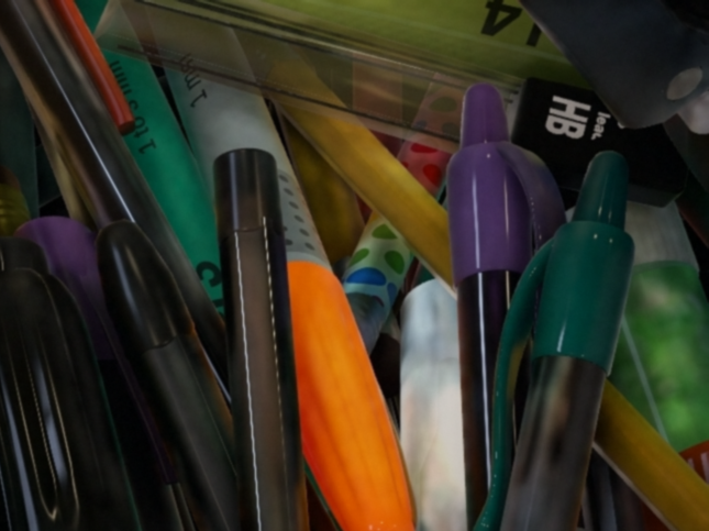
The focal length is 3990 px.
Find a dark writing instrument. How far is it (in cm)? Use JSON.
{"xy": [187, 424], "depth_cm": 47.6}
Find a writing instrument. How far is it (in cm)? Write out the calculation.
Location: (553, 450)
Edges: (494, 380), (600, 403)
Apparent size = √((600 − 494)² + (403 − 380)²) = 108 px
Physical size ≈ 1.3 cm
Depth = focal length × physical size ÷ apparent size = 3990 × 1.3 ÷ 108 = 48.0 cm
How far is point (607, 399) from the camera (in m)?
0.487
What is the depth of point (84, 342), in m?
0.483
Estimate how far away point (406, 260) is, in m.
0.533
